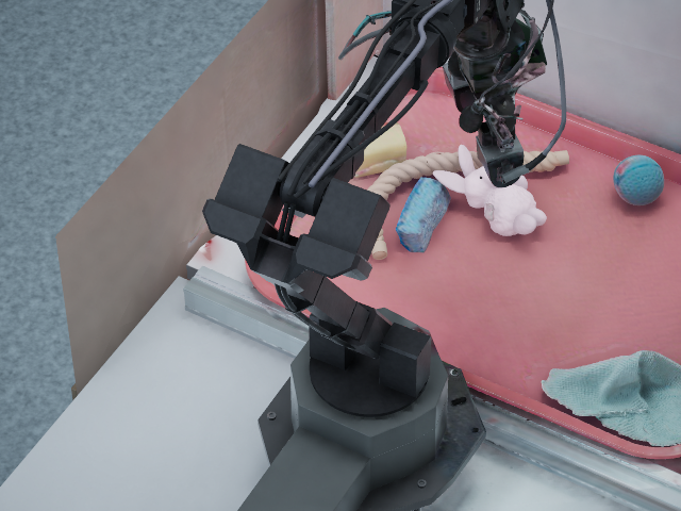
[request] What is the depth value of the teal cloth at 632,410, in feet?
[reply] 6.5 feet
[request] Tell me how far into the scene point 544,162 sits, measured from the camera. Give it in feet.
[reply] 7.0 feet
[request] Less than 9.9 feet between the lens and the pink bunny at 510,220?
[reply] yes
[request] Camera-to-blue ball at 645,176 range, in feet?
[reply] 6.9 feet
[request] Distance between point 498,175 and point 210,430 please
Give it in feet.
[reply] 1.0 feet
[request] Give me the range from the camera to the blue sponge at 415,212. Give it in feet.
[reply] 6.9 feet
[request] Which of these two is further from the camera: point 45,212, point 212,289?
[reply] point 45,212
[request] Is point 199,360 more than 9.7 feet from where the picture was taken?
[reply] no
